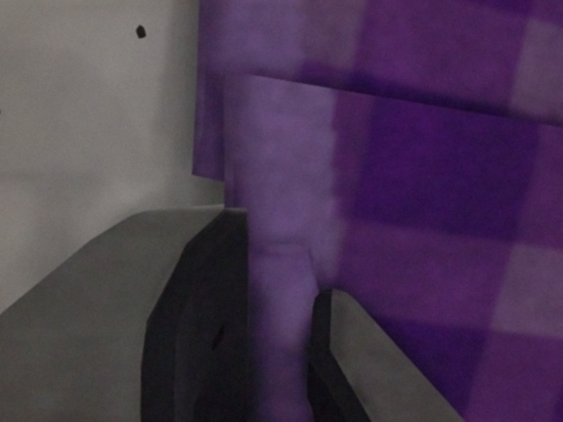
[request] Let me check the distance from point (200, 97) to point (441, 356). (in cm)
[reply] 5.4 cm
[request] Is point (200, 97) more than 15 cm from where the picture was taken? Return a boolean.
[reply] false
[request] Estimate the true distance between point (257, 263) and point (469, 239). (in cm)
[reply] 3.2 cm
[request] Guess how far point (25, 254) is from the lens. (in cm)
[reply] 10.3 cm
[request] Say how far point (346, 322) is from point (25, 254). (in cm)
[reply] 5.6 cm
